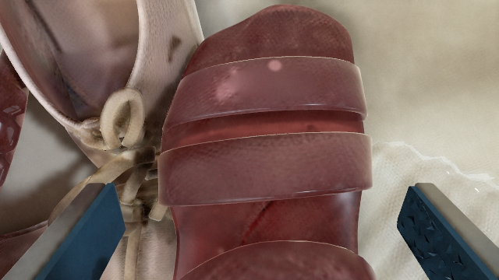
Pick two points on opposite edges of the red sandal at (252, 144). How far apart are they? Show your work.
Physical span ~ 7.5 cm
Endpoints: (160, 148), (371, 140)
Span in the image = sqrt((371 - 160)**2 + (148 - 140)**2) = 211 px
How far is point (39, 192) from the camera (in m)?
0.174
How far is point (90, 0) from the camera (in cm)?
11.7
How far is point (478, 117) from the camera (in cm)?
13.4
